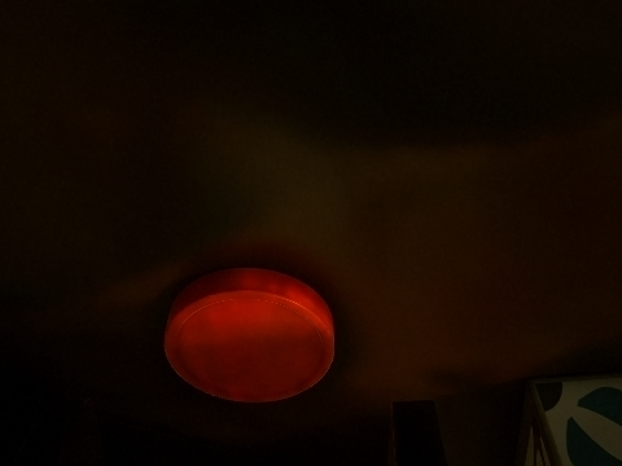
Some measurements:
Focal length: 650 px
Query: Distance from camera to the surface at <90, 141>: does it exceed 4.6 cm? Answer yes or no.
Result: yes
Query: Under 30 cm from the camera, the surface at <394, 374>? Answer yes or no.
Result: yes
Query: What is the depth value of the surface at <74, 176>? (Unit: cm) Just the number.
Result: 10.4
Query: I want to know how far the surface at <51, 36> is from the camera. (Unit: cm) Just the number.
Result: 8.9
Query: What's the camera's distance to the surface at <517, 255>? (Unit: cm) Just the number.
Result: 11.5
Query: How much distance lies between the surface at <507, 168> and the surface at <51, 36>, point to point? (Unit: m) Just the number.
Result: 0.070
